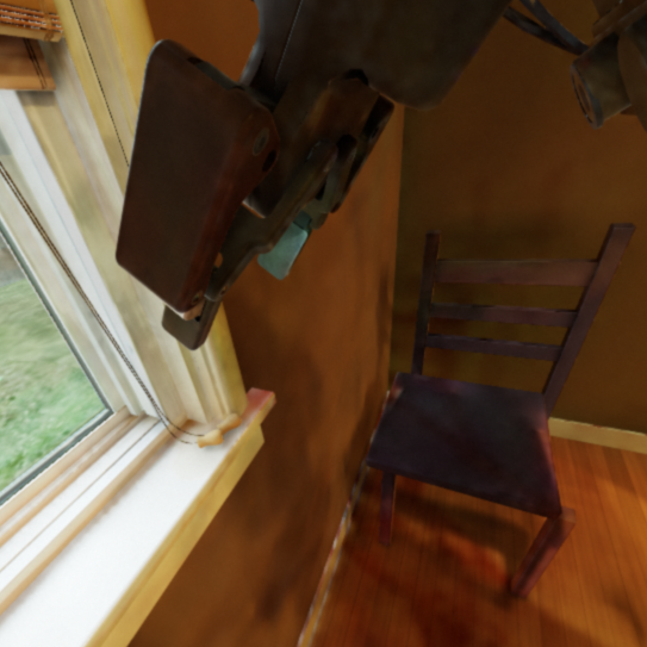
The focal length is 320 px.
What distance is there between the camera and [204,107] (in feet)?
0.239

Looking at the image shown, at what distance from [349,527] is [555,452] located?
98.4cm

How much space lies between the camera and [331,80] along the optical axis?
10.3 cm

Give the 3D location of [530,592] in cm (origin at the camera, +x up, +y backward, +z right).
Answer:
(-87.8, -102.6, 64.3)

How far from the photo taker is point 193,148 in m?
0.076

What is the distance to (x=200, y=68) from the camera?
7.5 centimetres

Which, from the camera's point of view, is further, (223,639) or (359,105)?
(223,639)

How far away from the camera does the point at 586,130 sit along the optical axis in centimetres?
117.4

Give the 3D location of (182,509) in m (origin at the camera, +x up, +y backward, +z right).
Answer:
(-0.196, -0.291, -0.150)

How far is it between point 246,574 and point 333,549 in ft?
2.246

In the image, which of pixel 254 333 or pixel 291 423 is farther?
pixel 291 423

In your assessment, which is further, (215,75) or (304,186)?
(304,186)

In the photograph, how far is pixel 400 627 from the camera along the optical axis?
3.023ft

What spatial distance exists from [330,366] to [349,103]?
0.722 metres

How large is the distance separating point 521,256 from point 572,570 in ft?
3.545

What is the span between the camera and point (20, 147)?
0.835 ft

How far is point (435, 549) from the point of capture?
1137mm
